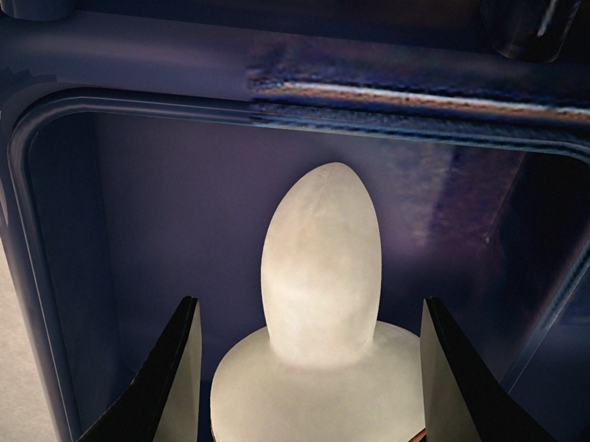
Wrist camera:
Depth-wise, point x=215, y=64 or point x=583, y=255: which comes first?
Point x=215, y=64 and point x=583, y=255 differ in depth, and the closer of them is point x=215, y=64.
Tell which is farther away: point x=245, y=381 or point x=565, y=186.
Of point x=245, y=381 and point x=565, y=186, the one farther from the camera is point x=245, y=381.
How far back from the lens is point x=169, y=343?
Point x=169, y=343 has a depth from the camera of 0.116 metres.
Measure how far point x=565, y=186 and point x=514, y=228 are from each other.
The distance of point x=565, y=186 from point x=514, y=228 is about 0.023 metres.
Say the depth of point x=515, y=230.
The distance from the camera to point x=515, y=230 is 0.147 metres.
How far off is point x=514, y=228 from whoever took this picture?
In this image, the depth of point x=514, y=228 is roughly 0.148 metres.
Give the 3D distance separating point x=169, y=343 and point x=245, y=381.
The direct distance between point x=169, y=343 and point x=245, y=381 works out to 0.045 metres.
What's the straight distance from point x=515, y=230 over to point x=215, y=64?
Taking depth into account, point x=515, y=230 and point x=215, y=64 are 0.080 metres apart.
